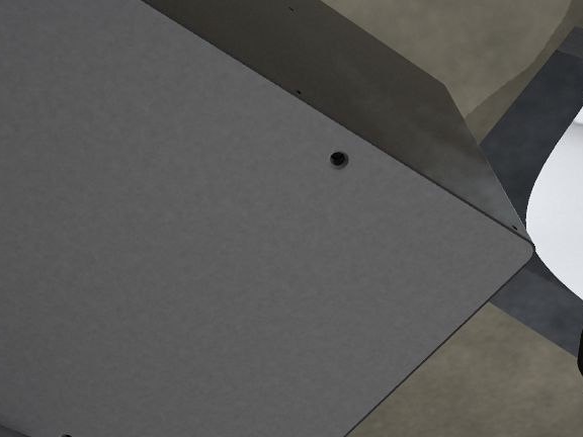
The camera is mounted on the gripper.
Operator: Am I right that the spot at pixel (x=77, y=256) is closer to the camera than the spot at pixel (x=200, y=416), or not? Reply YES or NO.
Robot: YES
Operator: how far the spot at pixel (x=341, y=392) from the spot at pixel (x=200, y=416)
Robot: about 4.2 in
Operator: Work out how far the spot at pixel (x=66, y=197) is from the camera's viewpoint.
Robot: about 16.6 in
